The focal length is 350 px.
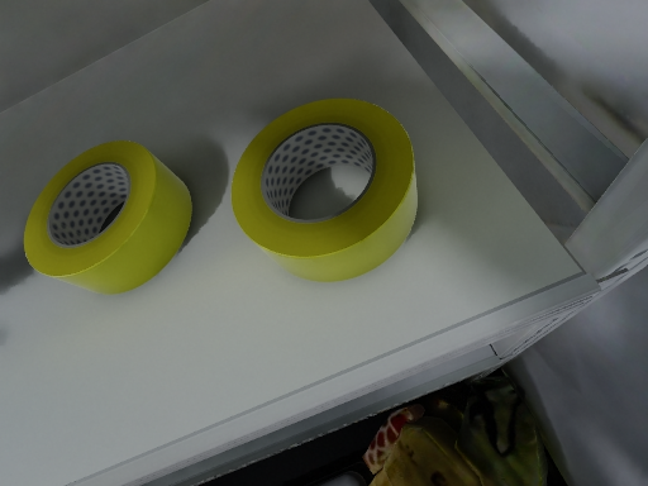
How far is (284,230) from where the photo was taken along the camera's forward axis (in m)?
0.225

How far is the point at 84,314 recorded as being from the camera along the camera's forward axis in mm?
303

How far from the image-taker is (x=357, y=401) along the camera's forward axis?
546 mm

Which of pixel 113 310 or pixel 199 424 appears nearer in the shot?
pixel 199 424

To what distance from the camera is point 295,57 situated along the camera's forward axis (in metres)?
0.368

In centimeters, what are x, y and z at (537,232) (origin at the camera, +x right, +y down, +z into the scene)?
(13.7, -0.7, 22.8)

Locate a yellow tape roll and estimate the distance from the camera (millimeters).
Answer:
[65, 260], 269 millimeters

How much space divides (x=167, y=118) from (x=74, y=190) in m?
0.126

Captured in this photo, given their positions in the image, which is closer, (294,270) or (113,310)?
(294,270)

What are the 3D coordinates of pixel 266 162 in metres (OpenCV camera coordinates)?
(-0.041, -0.057, 0.253)

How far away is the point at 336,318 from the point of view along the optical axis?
0.241 meters

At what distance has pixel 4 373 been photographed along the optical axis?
0.300 m

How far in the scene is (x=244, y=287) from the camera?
270mm

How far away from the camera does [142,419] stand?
249 mm

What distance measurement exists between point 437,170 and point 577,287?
119mm

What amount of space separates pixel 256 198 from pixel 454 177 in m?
0.144

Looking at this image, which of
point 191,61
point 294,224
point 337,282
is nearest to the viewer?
point 294,224

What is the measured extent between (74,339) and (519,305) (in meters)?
0.338
